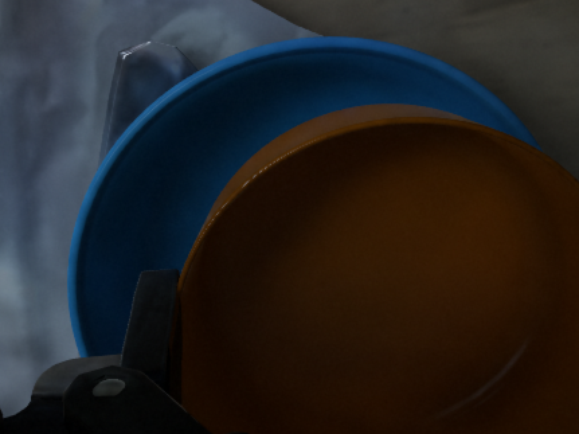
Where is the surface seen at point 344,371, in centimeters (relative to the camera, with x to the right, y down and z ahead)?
(1.1, 3.1, 18.6)

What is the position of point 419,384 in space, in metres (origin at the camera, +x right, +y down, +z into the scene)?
(0.026, 0.033, 0.188)

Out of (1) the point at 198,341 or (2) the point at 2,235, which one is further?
(2) the point at 2,235

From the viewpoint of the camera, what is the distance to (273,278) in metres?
0.178

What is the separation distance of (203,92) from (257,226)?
0.050 meters

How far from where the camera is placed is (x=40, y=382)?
12.7 cm

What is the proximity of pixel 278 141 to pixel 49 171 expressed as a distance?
4.12 inches

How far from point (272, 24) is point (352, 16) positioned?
22mm

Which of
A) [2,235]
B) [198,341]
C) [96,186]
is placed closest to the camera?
[198,341]

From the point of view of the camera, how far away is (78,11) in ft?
0.744

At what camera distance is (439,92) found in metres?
0.216

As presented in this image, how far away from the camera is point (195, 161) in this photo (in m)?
0.240

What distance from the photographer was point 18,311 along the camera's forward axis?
9.89 inches

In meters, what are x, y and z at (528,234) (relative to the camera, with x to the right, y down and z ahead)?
(0.045, 0.003, 0.178)

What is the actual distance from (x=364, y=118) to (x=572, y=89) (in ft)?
0.396

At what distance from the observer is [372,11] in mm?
238

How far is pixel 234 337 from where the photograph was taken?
18.1cm

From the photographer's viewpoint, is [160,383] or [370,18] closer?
[160,383]

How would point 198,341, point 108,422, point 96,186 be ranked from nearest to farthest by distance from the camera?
point 108,422 → point 198,341 → point 96,186

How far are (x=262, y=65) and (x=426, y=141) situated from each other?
5.2 centimetres

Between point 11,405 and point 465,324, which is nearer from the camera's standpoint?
point 465,324

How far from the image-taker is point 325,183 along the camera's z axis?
0.172 metres

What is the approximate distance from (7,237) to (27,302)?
0.020m
